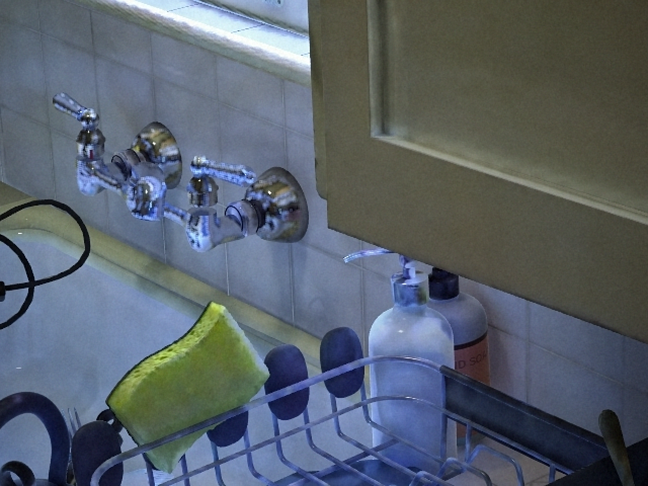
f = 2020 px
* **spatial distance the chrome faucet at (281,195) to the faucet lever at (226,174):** 0.09 m.
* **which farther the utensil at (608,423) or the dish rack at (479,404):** The dish rack.
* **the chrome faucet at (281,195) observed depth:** 1.89 m.
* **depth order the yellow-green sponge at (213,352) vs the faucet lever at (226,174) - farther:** The faucet lever.
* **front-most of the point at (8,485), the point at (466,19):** The point at (466,19).
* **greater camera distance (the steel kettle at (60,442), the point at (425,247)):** The steel kettle at (60,442).
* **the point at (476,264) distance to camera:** 1.20 m.
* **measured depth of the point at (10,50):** 2.28 m.
